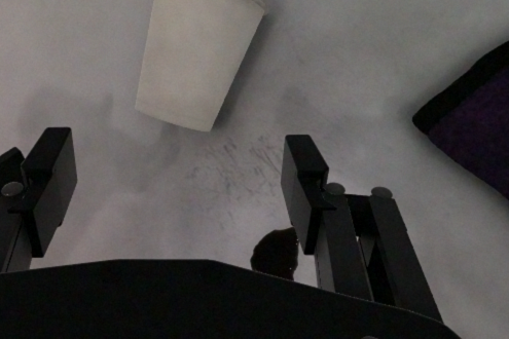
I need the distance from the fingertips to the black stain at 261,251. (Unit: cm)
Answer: 14.5
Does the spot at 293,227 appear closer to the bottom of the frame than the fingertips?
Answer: yes
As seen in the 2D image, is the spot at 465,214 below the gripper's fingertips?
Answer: yes
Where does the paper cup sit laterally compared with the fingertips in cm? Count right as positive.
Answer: 0.3
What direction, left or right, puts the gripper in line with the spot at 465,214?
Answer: right
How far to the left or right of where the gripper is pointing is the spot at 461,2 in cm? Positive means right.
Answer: 14.4
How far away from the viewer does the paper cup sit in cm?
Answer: 23.2
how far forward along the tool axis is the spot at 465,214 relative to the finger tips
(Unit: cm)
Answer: 5.4
